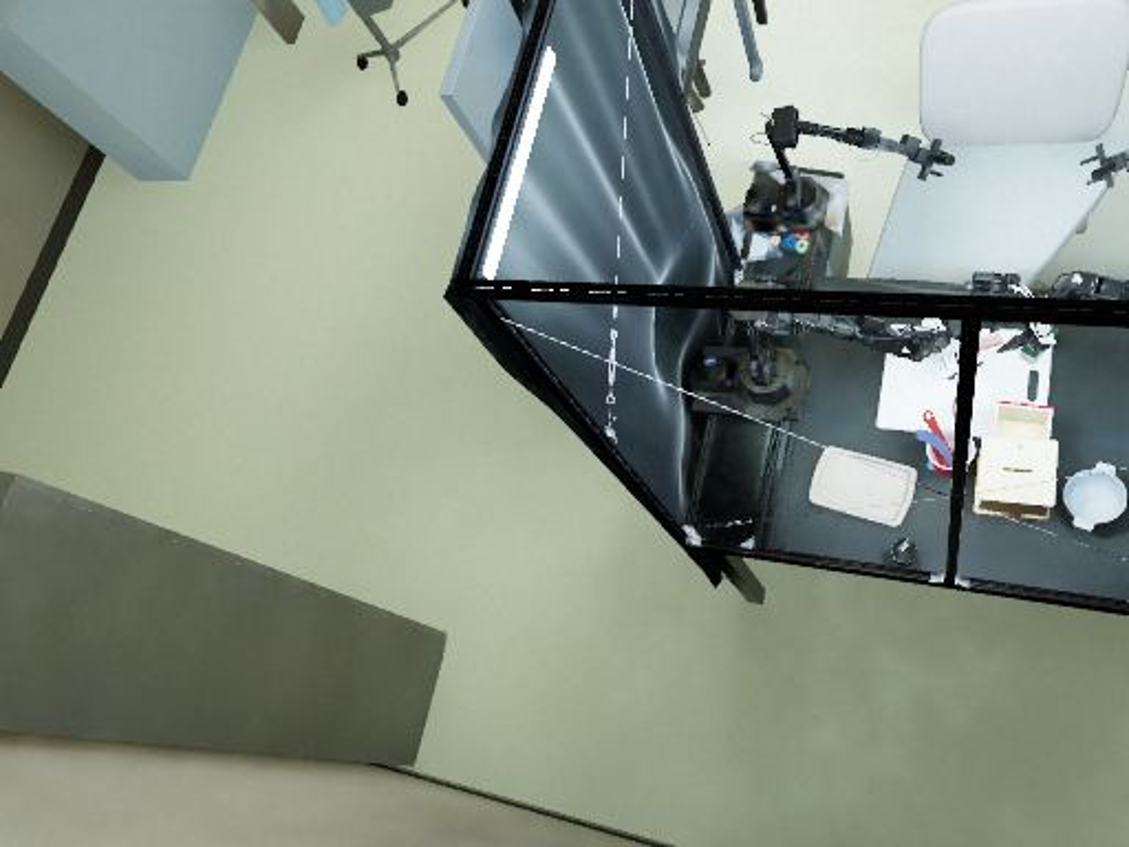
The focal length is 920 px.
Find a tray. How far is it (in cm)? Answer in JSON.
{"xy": [865, 484], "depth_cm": 218.9}
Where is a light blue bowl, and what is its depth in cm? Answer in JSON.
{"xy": [1094, 504], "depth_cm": 200.3}
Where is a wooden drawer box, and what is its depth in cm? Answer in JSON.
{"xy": [1006, 464], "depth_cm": 199.3}
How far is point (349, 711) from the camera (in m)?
2.719
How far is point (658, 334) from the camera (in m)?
2.214
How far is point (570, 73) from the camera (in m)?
1.481
